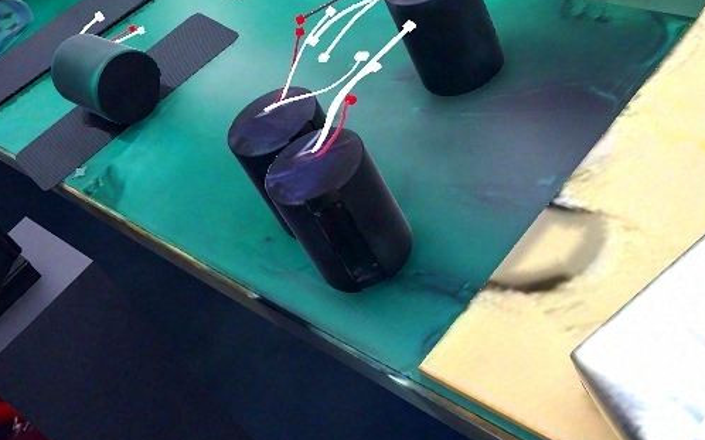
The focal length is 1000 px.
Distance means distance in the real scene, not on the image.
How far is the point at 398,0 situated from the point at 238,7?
1.181ft

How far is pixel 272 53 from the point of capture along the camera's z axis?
1.02m

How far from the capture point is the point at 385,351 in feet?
2.27

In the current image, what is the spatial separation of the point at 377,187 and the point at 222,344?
3.999ft

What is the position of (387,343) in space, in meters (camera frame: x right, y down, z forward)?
(0.024, 0.086, 0.698)

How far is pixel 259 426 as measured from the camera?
1694mm

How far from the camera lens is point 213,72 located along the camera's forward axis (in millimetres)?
1042

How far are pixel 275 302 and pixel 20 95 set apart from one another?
0.57 m

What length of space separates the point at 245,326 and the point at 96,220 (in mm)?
618

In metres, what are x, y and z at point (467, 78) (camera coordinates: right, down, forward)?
(0.096, -0.118, 0.835)

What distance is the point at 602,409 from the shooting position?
1.863ft

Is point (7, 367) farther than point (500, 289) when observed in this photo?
Yes

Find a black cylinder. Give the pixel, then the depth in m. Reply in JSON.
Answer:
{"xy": [467, 48], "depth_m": 0.818}

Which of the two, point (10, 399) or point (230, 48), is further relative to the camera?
point (230, 48)

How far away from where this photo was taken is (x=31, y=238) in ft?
3.19

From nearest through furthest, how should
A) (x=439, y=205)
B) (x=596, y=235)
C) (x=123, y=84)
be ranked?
(x=596, y=235) < (x=439, y=205) < (x=123, y=84)

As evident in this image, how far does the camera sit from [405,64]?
35.98 inches

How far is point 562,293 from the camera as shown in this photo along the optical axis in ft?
2.15
